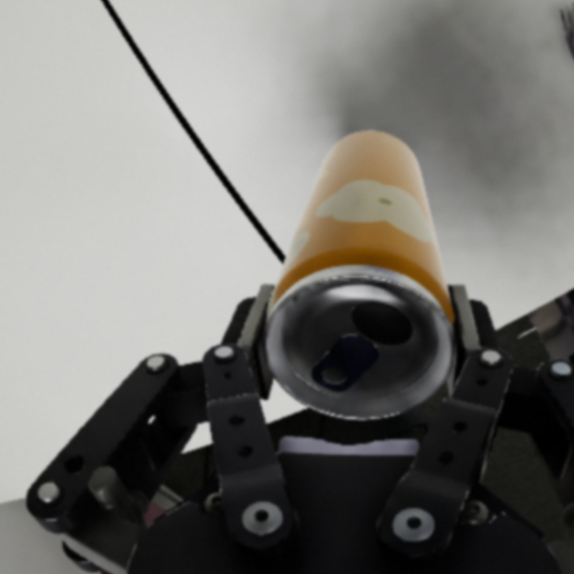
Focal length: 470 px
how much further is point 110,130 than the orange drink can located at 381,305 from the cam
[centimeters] 20.8 cm
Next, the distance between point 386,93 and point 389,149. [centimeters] 9.5 cm
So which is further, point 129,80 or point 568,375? Point 129,80
